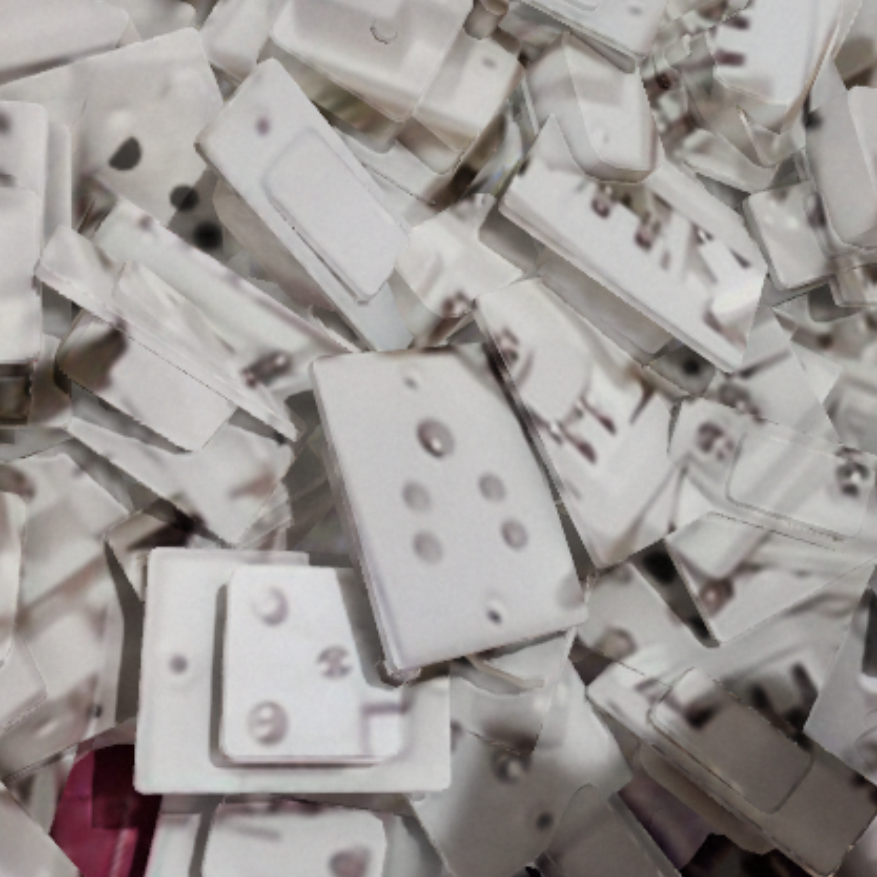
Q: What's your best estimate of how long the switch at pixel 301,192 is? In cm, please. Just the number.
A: 5.7
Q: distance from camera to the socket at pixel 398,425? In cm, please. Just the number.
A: 22.6
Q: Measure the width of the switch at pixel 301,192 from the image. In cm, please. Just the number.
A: 2.7
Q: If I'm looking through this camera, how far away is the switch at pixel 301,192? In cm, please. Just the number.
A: 22.7
